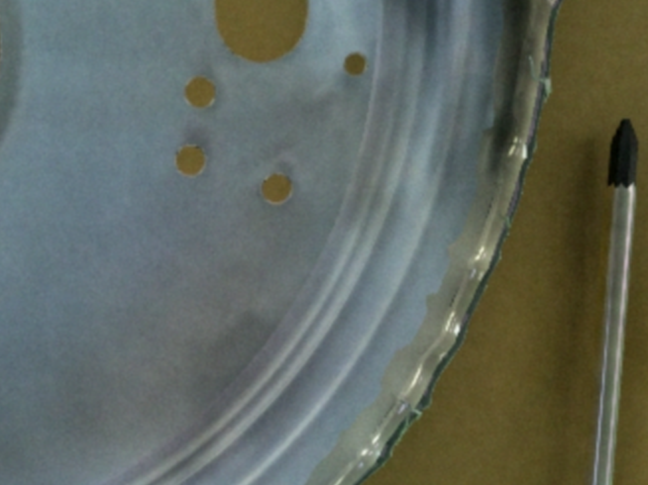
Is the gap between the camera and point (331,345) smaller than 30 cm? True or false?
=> True
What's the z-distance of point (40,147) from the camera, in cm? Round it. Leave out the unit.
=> 13
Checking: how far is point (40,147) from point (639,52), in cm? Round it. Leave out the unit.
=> 11
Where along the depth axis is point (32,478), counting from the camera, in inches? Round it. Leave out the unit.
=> 6
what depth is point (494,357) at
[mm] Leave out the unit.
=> 160
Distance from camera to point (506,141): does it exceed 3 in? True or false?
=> True
